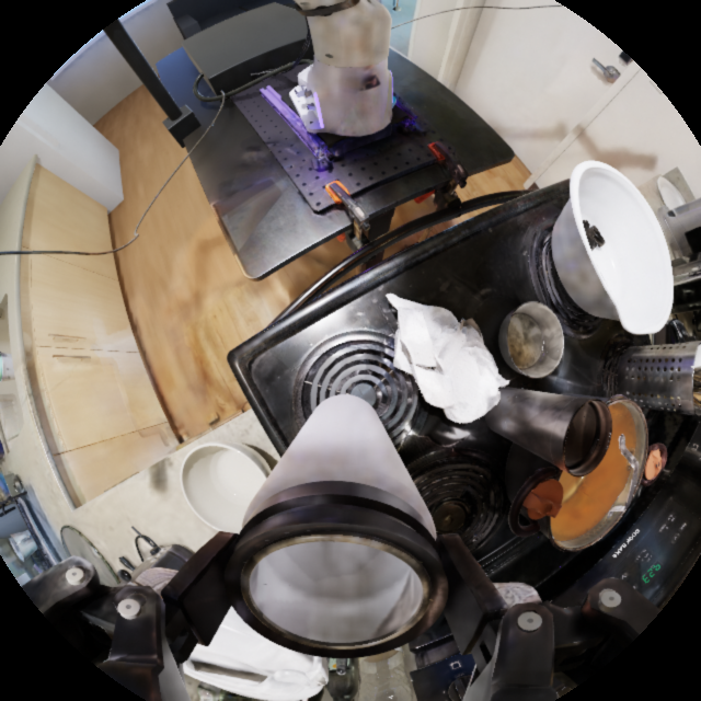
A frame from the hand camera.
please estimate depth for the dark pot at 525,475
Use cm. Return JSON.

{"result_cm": 31}

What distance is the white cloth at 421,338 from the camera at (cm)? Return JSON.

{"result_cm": 29}

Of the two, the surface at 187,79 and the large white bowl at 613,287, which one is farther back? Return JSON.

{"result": "surface at 187,79"}

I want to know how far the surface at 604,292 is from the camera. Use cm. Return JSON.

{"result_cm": 26}

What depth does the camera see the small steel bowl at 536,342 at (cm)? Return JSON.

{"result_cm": 38}

